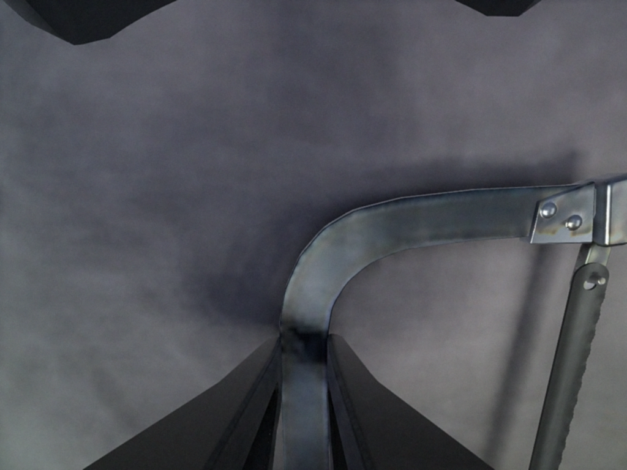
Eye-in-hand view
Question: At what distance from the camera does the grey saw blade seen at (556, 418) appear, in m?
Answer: The grey saw blade seen at (556, 418) sits about 0.091 m away.

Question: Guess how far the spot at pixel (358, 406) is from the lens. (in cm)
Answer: It's about 4.6 cm away.

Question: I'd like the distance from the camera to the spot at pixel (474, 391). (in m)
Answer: 0.116 m, roughly.

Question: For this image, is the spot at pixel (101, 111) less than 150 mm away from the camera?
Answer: yes

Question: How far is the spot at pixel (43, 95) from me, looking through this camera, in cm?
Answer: It's roughly 7.9 cm from the lens.

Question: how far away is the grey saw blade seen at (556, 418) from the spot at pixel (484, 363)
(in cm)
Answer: Somewhere around 2.6 cm.

